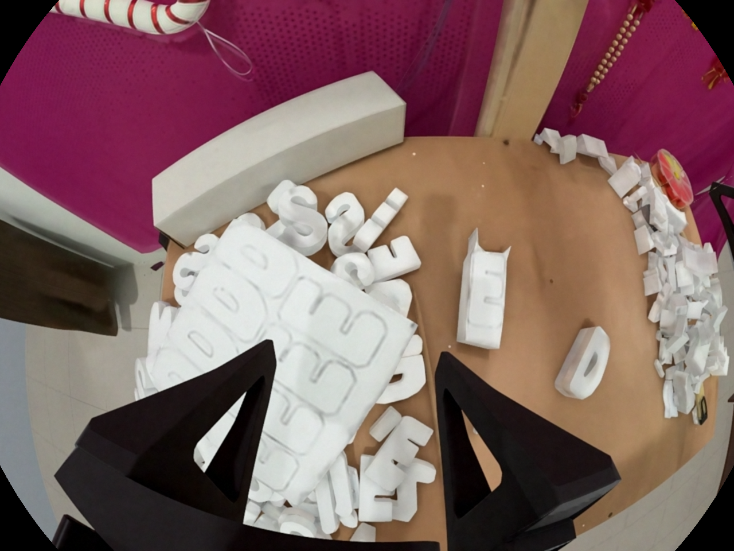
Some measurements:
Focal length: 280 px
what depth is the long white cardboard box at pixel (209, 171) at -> 22.6cm.
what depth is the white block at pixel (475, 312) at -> 21.5cm.
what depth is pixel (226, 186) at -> 23.0cm.
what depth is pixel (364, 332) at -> 16.5cm.
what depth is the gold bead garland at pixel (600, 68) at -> 24.2cm.
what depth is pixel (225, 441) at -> 7.9cm.
